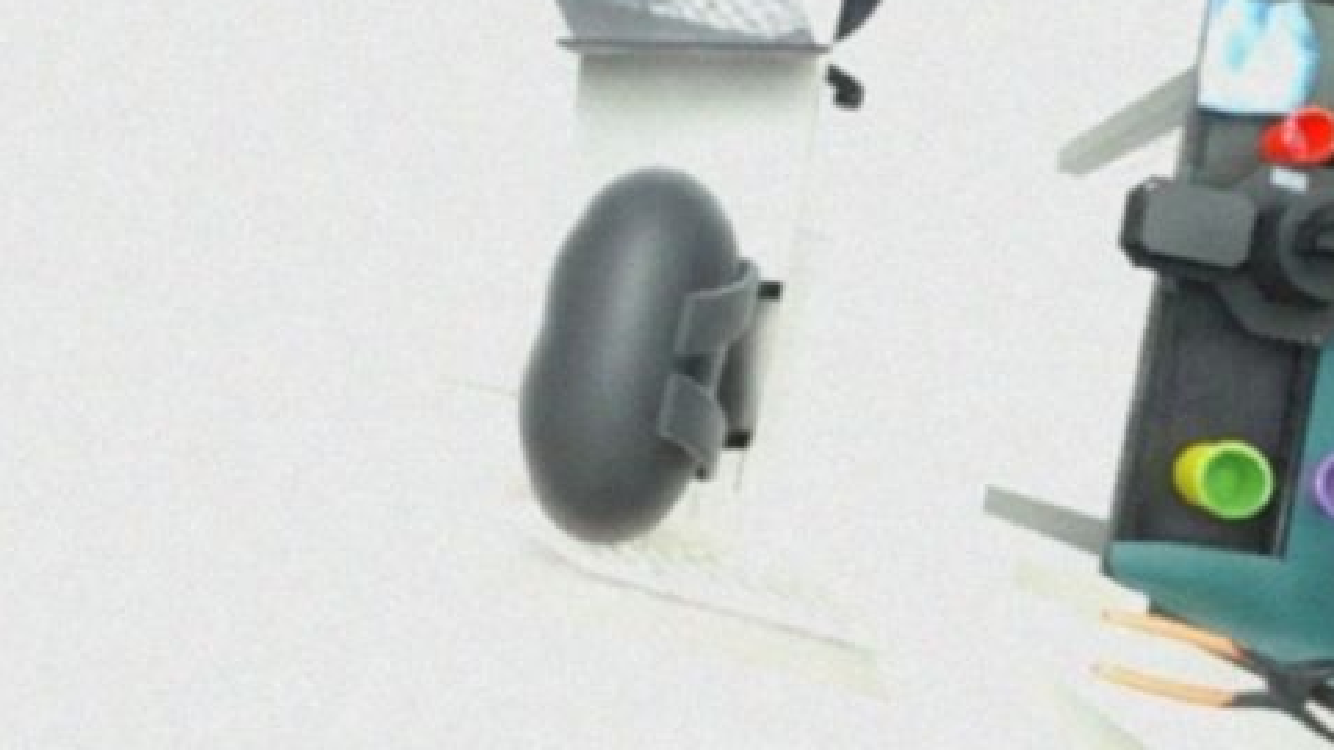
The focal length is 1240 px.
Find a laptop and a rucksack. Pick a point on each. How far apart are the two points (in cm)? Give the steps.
Laptop: at (637, 1), depth ≈ 153.2 cm
Rucksack: at (643, 244), depth ≈ 114.5 cm
Difference in the image plane ≈ 31.5 cm
Depth difference = 153.2 - 114.5 = 38.7 cm
Straight-line distance = √(difference in the image plane² + depth difference²) = √(31.5² + 38.7²) = 49.9 cm
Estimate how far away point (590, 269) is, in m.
1.157
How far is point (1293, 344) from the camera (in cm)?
144.3
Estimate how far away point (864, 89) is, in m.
2.202
